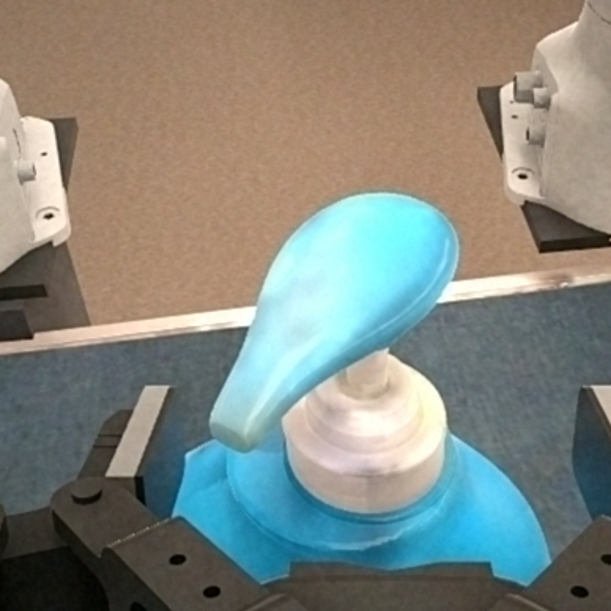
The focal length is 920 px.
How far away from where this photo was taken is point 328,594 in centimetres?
13.3

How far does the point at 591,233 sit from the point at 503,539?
43.4 centimetres

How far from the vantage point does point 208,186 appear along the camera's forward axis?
6.413ft

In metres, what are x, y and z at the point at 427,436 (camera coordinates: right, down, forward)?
(0.027, 0.029, 0.199)

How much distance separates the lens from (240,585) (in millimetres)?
127

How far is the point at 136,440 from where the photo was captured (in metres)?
0.175

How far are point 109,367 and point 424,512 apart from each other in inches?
15.22

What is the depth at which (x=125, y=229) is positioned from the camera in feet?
6.112

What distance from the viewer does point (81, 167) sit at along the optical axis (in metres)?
2.027

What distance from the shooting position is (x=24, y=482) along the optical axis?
1.651ft

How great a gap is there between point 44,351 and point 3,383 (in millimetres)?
32

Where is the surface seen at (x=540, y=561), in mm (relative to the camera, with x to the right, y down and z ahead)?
(61, 66, 233)

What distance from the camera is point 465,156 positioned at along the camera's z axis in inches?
78.41

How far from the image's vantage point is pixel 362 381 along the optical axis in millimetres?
194

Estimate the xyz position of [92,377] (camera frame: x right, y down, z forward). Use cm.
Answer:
(-12.7, 4.3, 55.7)

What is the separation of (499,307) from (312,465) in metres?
0.406
